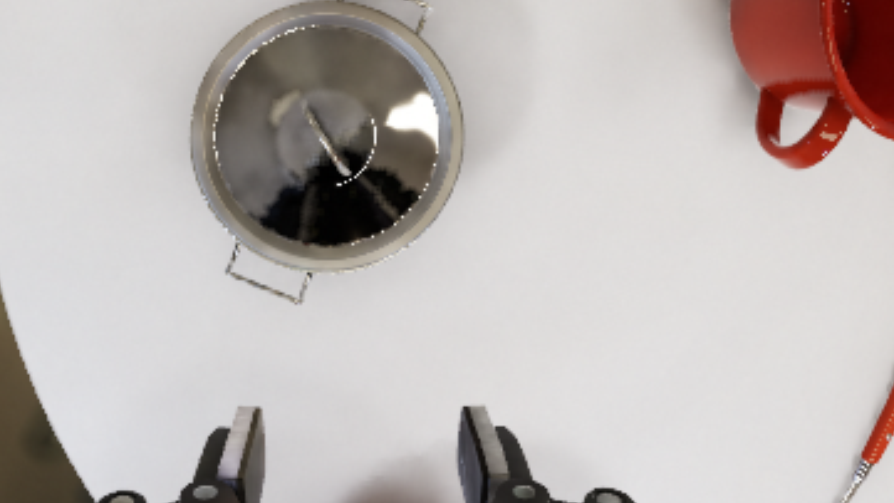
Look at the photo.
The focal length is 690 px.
Is the silver cookware at (340,162)'s width under 20 centimetres? (Y/N) Y
Identify whichever of the fork at (885,419) and the silver cookware at (340,162) lies farther from the camera. The fork
